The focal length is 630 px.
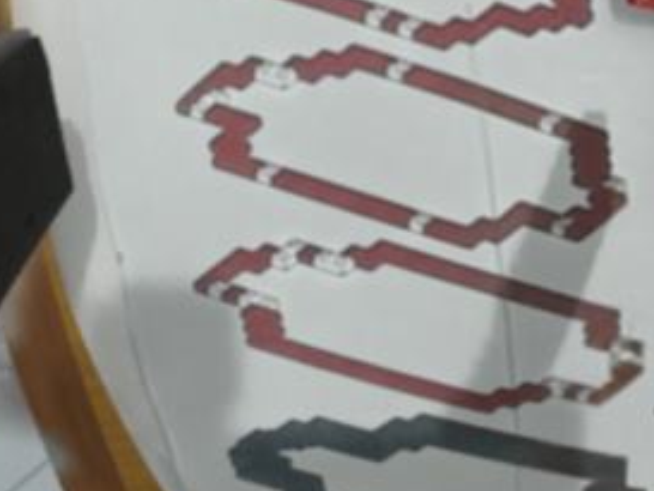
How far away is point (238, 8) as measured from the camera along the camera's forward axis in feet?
0.334

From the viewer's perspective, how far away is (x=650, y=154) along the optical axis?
0.338 ft

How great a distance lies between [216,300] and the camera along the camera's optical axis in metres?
0.119

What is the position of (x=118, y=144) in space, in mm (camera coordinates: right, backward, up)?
(-39, -111, 18)

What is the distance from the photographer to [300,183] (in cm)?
11.0

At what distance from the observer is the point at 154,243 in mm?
116

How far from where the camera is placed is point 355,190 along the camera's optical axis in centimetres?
11.0

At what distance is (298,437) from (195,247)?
45 mm

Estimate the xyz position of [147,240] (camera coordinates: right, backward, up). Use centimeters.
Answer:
(-3.4, -11.6, 0.0)

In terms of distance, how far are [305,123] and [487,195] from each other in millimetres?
34

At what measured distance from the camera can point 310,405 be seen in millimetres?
124

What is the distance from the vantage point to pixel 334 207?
0.111m

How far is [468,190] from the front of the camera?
108mm

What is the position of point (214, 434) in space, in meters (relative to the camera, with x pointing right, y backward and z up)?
(-0.024, -0.128, -0.040)
